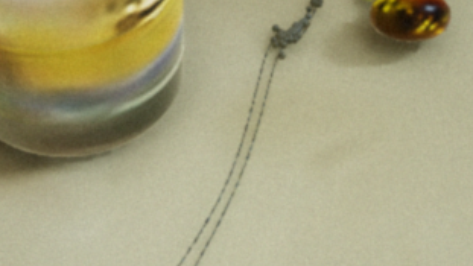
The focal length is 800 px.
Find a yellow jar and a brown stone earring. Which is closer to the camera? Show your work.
Yellow jar: at (111, 90), depth ≈ 20.0 cm
Brown stone earring: at (423, 19), depth ≈ 23.4 cm
Compare the depths: 20.0 < 23.4
Closer: yellow jar
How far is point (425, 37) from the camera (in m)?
0.238
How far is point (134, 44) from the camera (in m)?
0.193
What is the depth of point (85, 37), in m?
0.184
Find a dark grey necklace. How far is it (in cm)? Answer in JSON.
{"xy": [280, 35], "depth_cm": 24.5}
